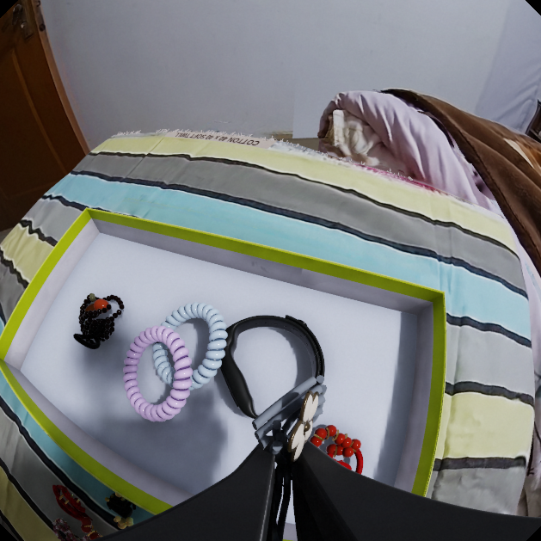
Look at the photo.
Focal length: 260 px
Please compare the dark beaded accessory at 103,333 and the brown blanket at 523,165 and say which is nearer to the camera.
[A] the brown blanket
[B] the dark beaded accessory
B
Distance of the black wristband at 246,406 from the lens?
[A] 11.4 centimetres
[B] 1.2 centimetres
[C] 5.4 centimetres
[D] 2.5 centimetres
A
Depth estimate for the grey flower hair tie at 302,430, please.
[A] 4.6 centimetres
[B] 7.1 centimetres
A
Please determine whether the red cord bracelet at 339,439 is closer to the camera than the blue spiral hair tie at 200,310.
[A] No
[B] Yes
B
